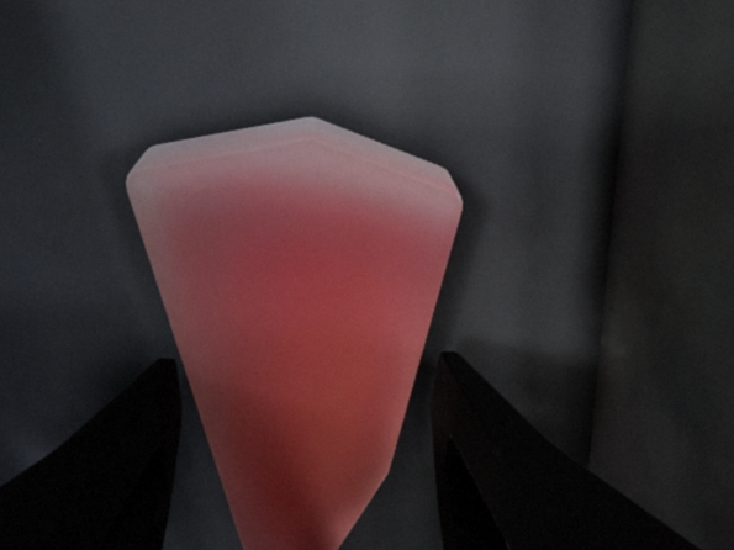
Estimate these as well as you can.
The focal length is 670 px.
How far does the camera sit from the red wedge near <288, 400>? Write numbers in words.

one hundred ten millimetres

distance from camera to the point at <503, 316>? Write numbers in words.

one hundred twenty-five millimetres

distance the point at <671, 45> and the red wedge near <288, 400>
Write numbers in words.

seventy-seven millimetres

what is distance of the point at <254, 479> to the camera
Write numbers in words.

one hundred eighteen millimetres

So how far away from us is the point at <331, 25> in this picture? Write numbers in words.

one hundred millimetres

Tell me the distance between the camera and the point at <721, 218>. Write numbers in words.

eighty-three millimetres

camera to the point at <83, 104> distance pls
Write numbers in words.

one hundred three millimetres

